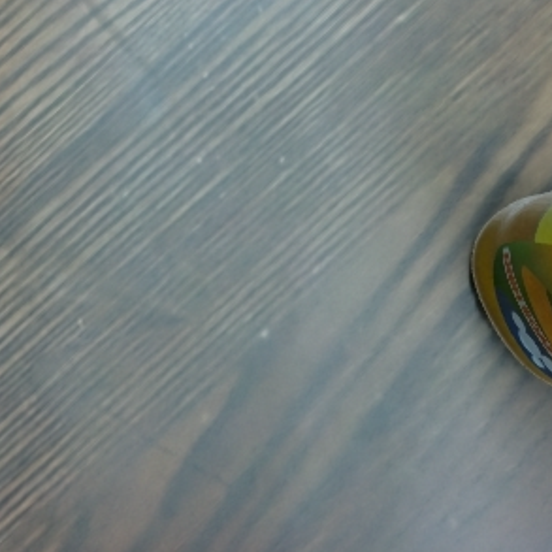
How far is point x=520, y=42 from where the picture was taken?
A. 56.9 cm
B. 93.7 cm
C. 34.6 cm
C
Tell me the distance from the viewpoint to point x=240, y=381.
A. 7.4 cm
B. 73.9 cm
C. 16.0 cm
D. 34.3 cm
D
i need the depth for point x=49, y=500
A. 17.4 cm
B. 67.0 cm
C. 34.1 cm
C
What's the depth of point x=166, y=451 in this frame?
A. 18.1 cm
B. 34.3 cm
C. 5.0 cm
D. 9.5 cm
B
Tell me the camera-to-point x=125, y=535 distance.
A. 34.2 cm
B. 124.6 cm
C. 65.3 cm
A
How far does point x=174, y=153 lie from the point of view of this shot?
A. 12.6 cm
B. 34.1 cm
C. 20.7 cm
B
